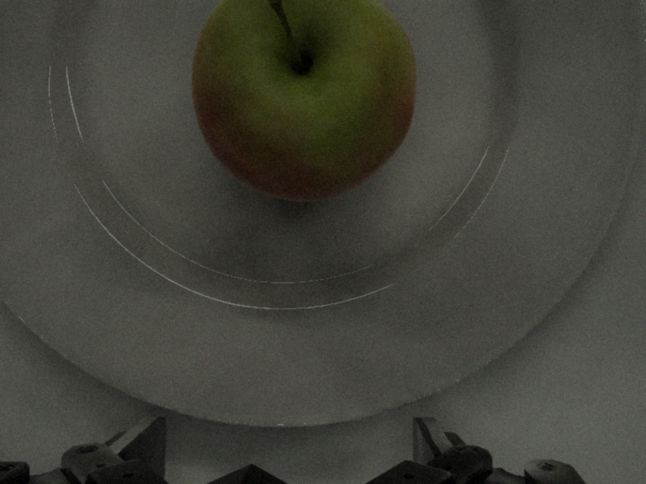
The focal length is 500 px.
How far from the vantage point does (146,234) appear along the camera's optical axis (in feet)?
0.623

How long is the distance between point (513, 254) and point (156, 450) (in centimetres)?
13.8

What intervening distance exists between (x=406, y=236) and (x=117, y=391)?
129 mm

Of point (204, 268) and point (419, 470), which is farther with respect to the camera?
point (204, 268)

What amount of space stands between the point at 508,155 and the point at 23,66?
0.181 meters

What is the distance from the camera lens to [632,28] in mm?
175

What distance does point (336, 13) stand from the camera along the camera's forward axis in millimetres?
128

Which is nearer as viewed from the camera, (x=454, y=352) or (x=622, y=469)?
(x=454, y=352)

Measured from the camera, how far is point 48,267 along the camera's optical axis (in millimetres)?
175

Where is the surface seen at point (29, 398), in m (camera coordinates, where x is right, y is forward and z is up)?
(-0.116, 0.198, -0.062)

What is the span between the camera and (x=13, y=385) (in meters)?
0.199

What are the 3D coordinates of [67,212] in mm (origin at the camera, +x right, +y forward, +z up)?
(-92, 181, 11)

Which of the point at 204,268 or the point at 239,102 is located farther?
the point at 204,268

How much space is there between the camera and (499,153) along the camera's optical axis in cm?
18.7

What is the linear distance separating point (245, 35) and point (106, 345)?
0.113 metres

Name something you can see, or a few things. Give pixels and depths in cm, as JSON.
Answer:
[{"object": "apple", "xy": [279, 102], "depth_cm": 12.6}]

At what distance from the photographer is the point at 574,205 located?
175 millimetres

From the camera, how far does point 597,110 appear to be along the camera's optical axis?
0.177 meters
